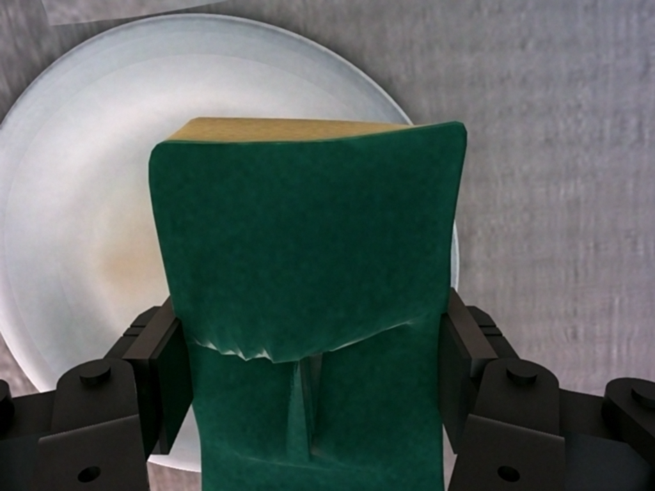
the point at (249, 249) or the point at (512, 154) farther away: The point at (512, 154).
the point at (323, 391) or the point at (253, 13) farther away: The point at (253, 13).
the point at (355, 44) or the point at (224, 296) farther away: The point at (355, 44).
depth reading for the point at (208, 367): 114 millimeters.
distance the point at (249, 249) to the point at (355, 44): 99 millimeters.
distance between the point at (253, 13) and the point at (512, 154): 101 millimeters.
